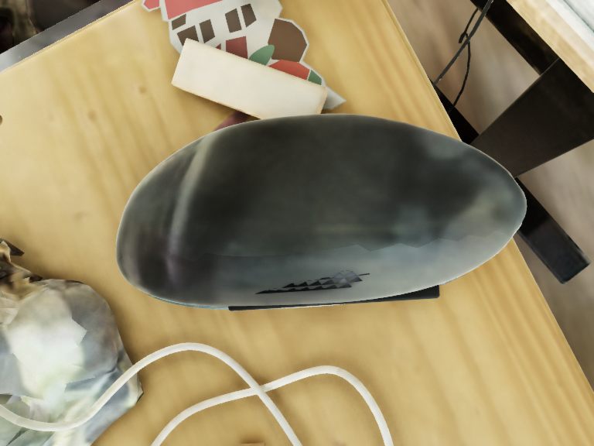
Prompt: camera to the cream wooden block at (x=274, y=96) distance pls
(Unit: millimeters) Leave out the unit.
Response: 241

Prompt: Q: distance between the spot at pixel (x=456, y=254) and the spot at pixel (x=281, y=313)? (Unit: millimeters) Leave out the unit.
Response: 98

Prompt: what depth is the white charging cable at (x=269, y=403) at
(Unit: millimeters) Leave out the unit.
Response: 239

Prompt: how much farther is the spot at pixel (x=546, y=286) compared to the spot at pixel (x=78, y=139)
(Unit: millimeters) Leave out the unit.
Response: 857

Prompt: At what distance from the camera does the spot at pixel (x=456, y=254) appear? (Unit: millimeters) Leave out the unit.
Response: 188

Prompt: is the spot at pixel (x=281, y=313) more distant from the lens than the spot at pixel (x=592, y=301)
Response: No

